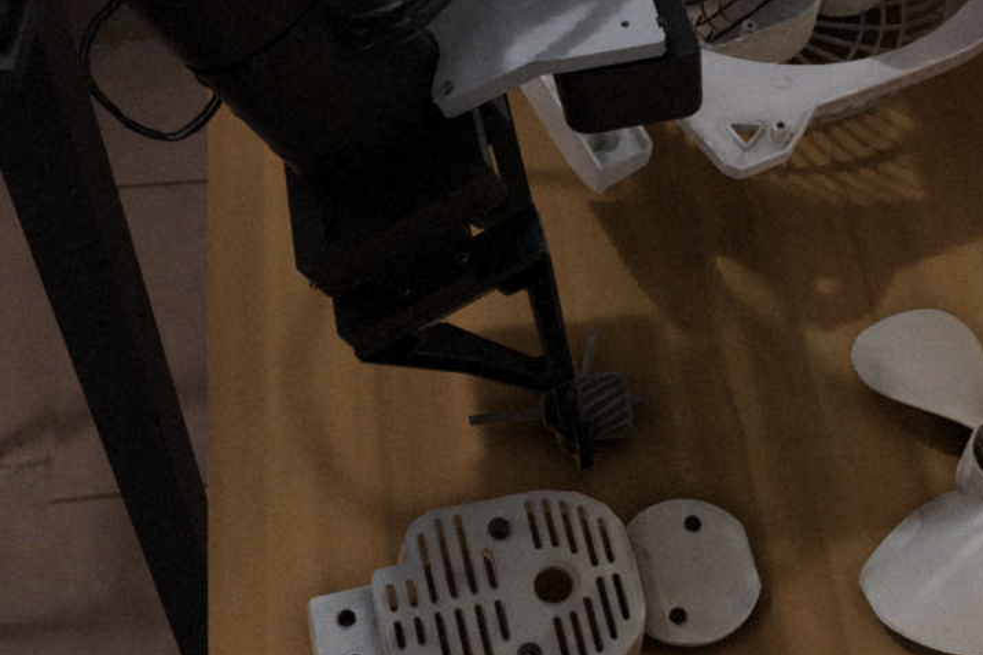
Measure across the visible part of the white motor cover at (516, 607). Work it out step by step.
Physical size ≈ 15.6 cm
Opposite edges: (312, 647), (753, 561)
Apparent size = √((753 - 312)² + (647 - 561)²) = 449 px
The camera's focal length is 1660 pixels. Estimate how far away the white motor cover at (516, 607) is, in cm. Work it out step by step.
Distance = focal length · physical size / apparent size = 1660 · 15.6 / 449 = 57.7 cm
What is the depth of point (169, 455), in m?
1.117
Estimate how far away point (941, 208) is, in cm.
71.8
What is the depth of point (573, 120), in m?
0.490
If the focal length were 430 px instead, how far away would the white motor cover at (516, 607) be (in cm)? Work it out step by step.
Distance = focal length · physical size / apparent size = 430 · 15.6 / 449 = 14.9 cm
